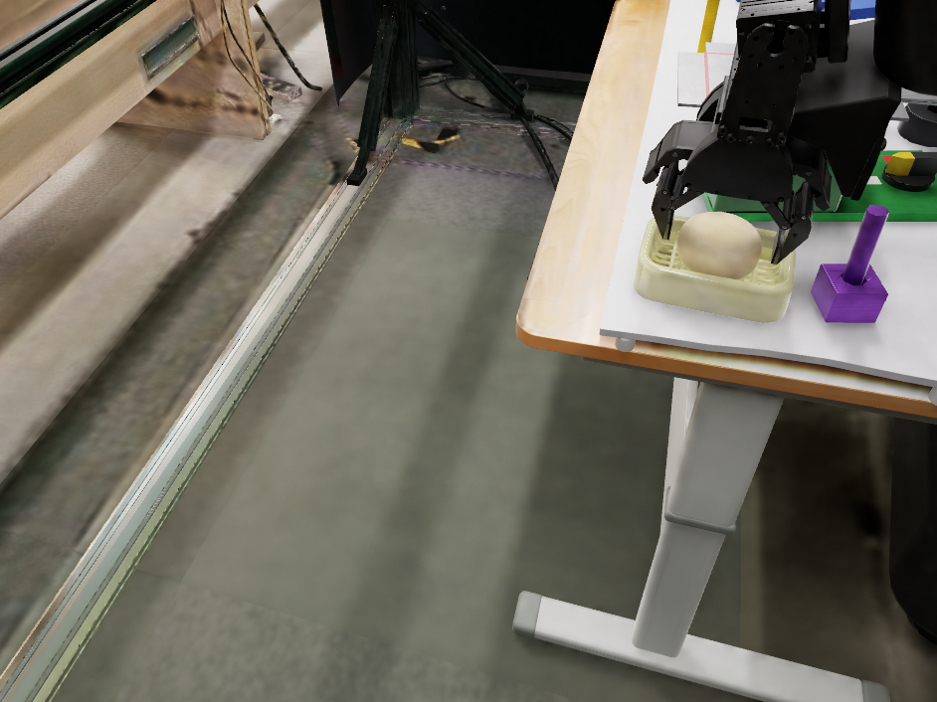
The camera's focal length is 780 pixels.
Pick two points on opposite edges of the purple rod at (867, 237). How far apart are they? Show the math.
Physical size ~ 7.0 cm
Opposite edges: (850, 284), (880, 204)
Size in pixels = sqrt((880 - 850)**2 + (284 - 204)**2) = 85 px
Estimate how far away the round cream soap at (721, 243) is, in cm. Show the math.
Physical size ~ 6.5 cm
Opposite edges: (678, 236), (760, 251)
Size in pixels = sqrt((760 - 678)**2 + (251 - 236)**2) = 83 px
Distance = focal length * physical size / size in pixels = 780 * 6.5 / 83 = 61.1 cm
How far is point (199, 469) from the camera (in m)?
1.31
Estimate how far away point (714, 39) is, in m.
1.05
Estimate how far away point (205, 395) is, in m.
1.41
